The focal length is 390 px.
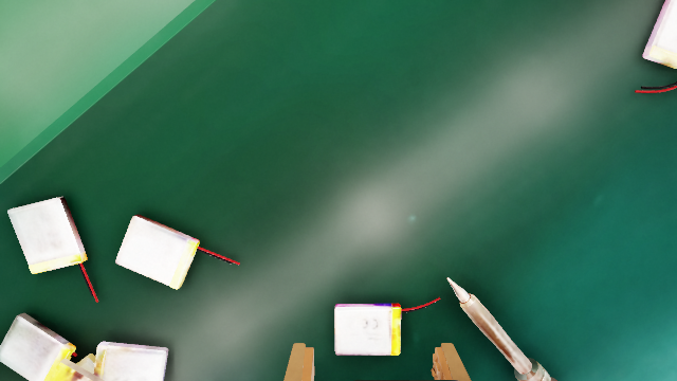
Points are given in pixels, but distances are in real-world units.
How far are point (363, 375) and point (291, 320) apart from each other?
0.040 meters

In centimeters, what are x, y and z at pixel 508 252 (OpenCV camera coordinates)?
(7.0, 2.5, 16.2)

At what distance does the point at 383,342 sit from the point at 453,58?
0.116 m

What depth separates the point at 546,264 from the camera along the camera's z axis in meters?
0.163

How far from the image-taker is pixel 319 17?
0.477 feet

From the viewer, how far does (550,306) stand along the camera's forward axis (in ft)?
0.546

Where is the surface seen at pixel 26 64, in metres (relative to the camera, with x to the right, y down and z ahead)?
(-0.117, -0.047, 0.148)

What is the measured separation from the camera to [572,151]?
0.508ft

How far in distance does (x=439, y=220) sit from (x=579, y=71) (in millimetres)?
77

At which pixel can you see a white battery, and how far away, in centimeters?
[371, 334], 16.3 centimeters

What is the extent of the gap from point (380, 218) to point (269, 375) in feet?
0.276

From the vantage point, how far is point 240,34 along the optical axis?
146 mm

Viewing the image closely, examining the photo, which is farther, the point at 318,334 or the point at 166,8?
the point at 318,334

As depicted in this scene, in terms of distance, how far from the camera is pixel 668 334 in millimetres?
169

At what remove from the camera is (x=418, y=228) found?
0.160 metres

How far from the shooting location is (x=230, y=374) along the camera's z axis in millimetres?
171

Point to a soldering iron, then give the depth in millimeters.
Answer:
(505, 343), 156 millimeters
